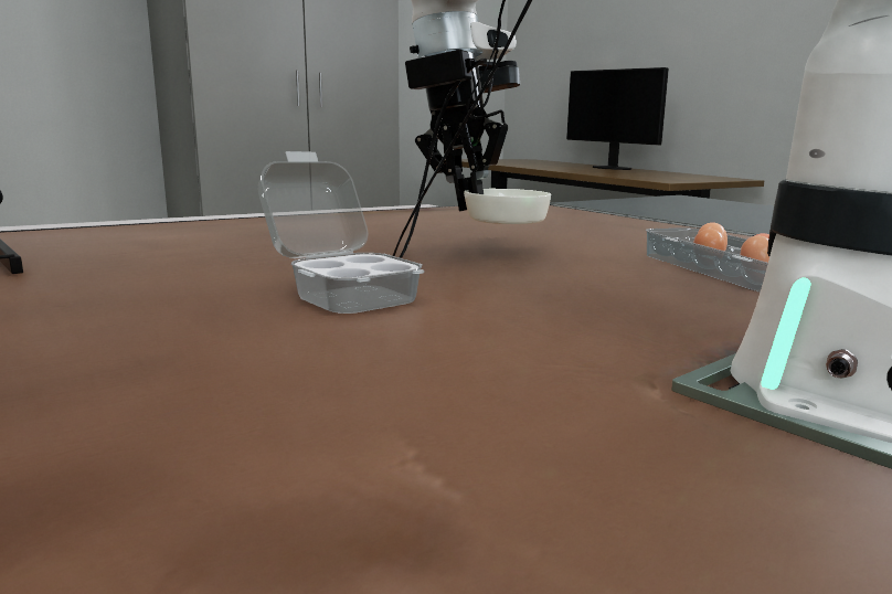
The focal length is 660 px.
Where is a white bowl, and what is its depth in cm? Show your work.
Pixel: (509, 209)
Endpoints: (466, 206), (548, 206)
Size in pixels = 548 - 466 = 82 px
True size ≈ 10.9 cm
Depth = focal length · true size / size in pixels = 660 · 10.9 / 82 = 87.7 cm
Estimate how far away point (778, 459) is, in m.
0.361
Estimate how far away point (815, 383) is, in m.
0.411
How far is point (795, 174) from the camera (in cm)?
42.8
